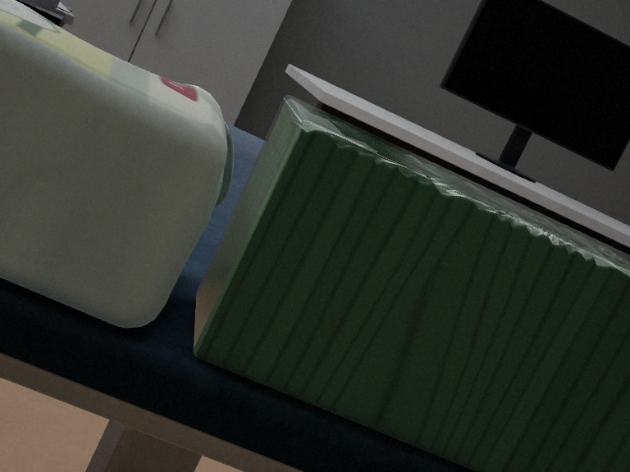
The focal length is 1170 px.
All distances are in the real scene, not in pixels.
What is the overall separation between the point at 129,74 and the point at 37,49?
0.031 meters

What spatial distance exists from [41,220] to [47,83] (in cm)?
3.9

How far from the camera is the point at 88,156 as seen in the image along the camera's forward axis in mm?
333

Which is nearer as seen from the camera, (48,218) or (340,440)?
(48,218)

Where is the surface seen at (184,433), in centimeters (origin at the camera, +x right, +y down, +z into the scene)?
(-4.0, 6.0, 35.6)

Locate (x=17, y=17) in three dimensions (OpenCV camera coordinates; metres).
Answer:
(-0.089, -0.065, 0.348)

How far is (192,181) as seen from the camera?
34.0 centimetres

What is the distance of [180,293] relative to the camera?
1.384 ft

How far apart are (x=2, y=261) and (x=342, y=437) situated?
0.115 m

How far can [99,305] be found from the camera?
342 millimetres

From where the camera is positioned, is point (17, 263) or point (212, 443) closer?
point (17, 263)

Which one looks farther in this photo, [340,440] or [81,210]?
[340,440]

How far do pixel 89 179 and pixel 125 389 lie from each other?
63 millimetres

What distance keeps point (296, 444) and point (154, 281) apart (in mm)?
67

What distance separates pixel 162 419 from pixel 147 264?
0.162ft

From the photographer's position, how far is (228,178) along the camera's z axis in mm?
442

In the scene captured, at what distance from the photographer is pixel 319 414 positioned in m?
0.363

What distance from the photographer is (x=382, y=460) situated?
1.192 feet

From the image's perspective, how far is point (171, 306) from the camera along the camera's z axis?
40.2 centimetres

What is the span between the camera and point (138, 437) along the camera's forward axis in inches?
27.28

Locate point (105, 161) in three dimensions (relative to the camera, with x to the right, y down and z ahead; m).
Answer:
(-0.060, -0.022, 0.334)
